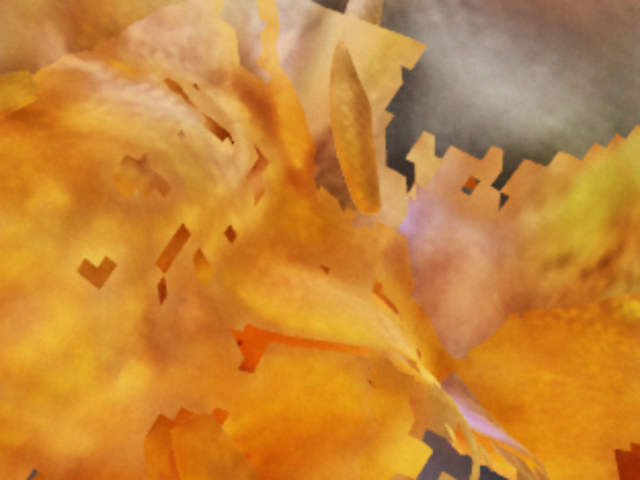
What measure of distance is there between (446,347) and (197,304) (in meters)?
0.039

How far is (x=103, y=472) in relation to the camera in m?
0.096

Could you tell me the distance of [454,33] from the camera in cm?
13.8

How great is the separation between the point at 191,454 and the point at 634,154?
6.9cm

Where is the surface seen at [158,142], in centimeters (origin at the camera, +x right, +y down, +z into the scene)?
(-1.8, -1.1, 10.5)

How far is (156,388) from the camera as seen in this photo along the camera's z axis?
0.099 meters

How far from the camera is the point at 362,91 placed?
0.415 ft

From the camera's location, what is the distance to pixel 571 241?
129 millimetres

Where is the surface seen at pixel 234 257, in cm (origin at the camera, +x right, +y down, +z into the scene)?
(-1.0, 0.2, 11.3)

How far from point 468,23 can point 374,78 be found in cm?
2.1

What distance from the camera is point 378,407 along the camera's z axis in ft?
0.306

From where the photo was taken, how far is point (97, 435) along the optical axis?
97 mm

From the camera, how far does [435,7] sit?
13.7 centimetres

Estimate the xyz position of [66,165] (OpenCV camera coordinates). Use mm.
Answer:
(-26, -8, 100)

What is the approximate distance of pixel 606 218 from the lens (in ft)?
0.417
